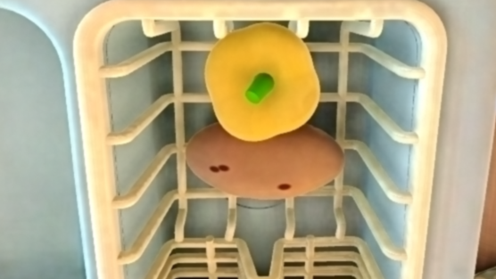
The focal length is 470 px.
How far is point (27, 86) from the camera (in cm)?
22.6
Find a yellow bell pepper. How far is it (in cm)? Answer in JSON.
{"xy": [258, 89], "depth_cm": 15.8}
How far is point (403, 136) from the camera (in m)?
0.175
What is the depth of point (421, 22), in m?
0.162
